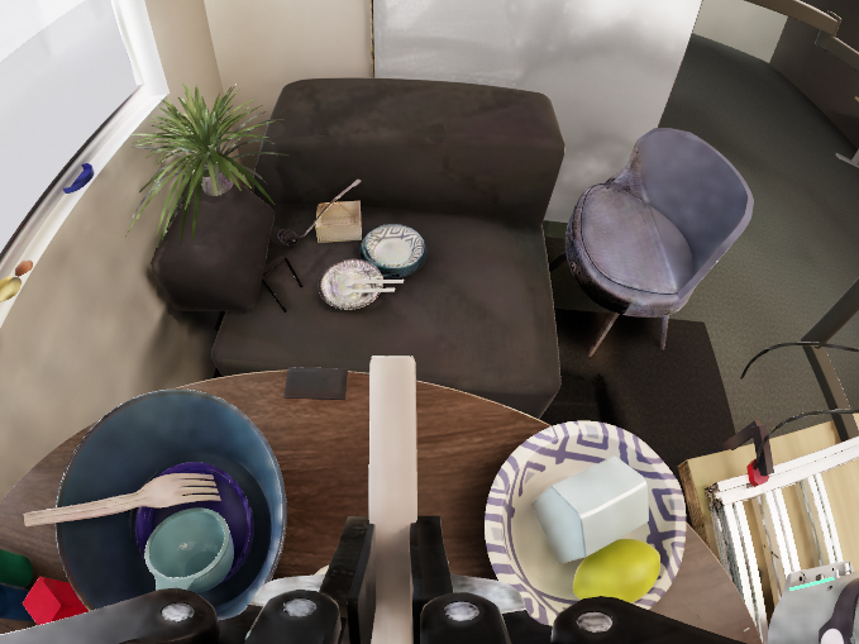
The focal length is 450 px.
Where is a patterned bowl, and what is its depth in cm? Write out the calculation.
Position in the image: (351, 268)
Edges: (317, 284), (383, 284)
Size in the image = 383 − 317 = 66 px
Real size ≈ 18.2 cm
Depth = focal length × real size ÷ size in the image = 450 × 18.2 ÷ 66 = 124.1 cm
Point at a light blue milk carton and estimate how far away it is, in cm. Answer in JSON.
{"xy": [566, 514], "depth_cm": 24.9}
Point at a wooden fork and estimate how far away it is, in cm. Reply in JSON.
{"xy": [167, 491], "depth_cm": 27.0}
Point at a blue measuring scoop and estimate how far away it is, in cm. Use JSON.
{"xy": [195, 538], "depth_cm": 27.8}
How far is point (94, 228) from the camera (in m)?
0.902
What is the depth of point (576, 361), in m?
1.645
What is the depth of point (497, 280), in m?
1.303
